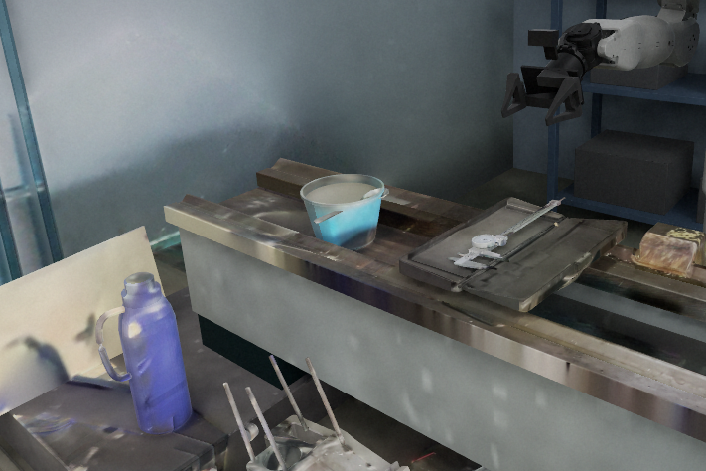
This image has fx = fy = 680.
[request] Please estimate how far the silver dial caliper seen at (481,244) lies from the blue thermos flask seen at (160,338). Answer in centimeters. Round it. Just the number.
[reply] 59
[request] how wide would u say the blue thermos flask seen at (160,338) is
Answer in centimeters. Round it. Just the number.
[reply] 13
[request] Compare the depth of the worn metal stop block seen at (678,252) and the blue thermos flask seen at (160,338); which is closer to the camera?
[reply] worn metal stop block
